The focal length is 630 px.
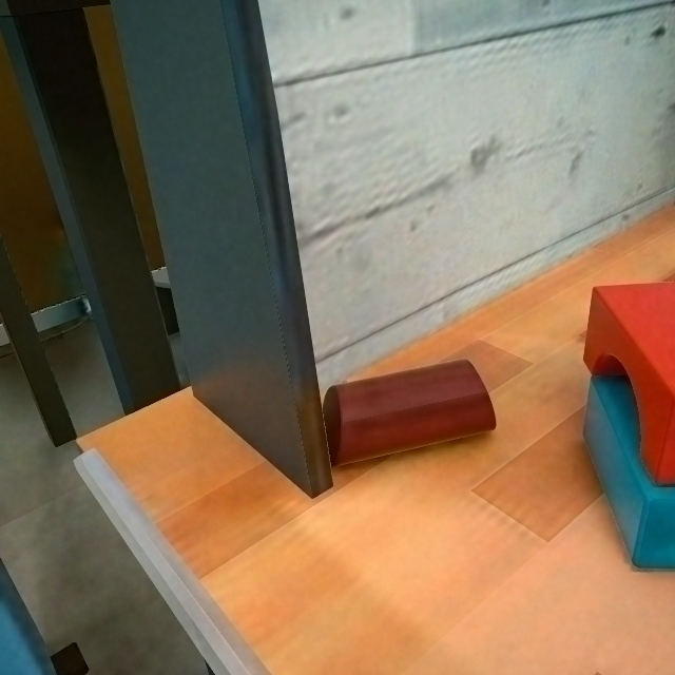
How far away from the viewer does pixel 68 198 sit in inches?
15.84

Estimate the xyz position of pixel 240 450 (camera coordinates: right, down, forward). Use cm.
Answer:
(-3.6, 4.2, 23.2)

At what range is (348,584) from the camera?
178 mm

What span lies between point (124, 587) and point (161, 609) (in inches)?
2.72

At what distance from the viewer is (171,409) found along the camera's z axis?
10.17 inches

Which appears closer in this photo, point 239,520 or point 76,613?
point 239,520

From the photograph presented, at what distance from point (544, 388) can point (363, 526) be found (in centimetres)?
9.9

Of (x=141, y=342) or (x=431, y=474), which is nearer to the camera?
(x=431, y=474)

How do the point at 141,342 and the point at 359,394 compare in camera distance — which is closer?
the point at 359,394

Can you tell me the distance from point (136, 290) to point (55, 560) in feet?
2.042

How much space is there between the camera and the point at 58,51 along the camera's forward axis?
1.200ft

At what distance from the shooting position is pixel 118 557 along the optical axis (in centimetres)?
88.9

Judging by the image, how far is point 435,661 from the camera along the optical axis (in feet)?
0.512

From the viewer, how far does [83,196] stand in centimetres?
40.3

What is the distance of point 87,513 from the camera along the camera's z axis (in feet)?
3.182

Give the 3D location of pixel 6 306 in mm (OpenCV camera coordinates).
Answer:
(-515, -48, 979)

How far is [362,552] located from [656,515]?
81mm
